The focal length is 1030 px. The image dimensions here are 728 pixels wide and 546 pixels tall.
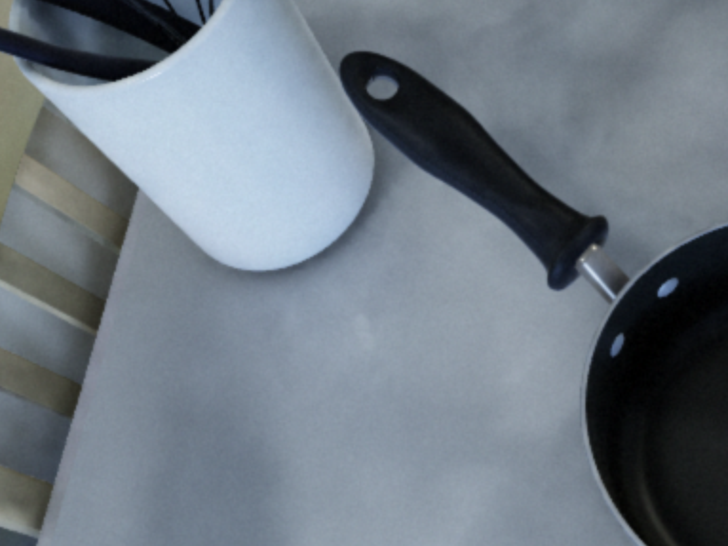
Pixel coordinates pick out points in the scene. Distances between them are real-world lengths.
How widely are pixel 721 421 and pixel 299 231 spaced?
0.758ft

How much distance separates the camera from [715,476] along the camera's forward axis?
0.455 meters

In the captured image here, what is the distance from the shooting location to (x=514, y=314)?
527 millimetres

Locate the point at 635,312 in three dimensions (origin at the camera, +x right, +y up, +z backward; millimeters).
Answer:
(118, -17, -448)

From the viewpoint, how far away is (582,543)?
467mm

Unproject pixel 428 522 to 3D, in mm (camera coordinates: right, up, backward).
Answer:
(31, -119, -494)

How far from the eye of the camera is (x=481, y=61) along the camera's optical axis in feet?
1.986

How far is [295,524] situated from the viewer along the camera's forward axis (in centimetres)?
51.6

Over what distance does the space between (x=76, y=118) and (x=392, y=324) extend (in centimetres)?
19.2

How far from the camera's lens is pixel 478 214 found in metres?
0.561

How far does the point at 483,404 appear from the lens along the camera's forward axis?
20.14 inches

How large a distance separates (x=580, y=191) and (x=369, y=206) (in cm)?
11.8

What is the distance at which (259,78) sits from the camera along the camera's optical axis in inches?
18.29

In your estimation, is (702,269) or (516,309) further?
(516,309)

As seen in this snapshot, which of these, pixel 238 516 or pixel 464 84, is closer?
pixel 238 516

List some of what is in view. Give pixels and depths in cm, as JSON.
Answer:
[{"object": "wire whisk", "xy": [166, 29], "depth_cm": 45.8}]

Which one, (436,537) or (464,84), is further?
(464,84)

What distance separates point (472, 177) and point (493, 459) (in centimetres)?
14.1
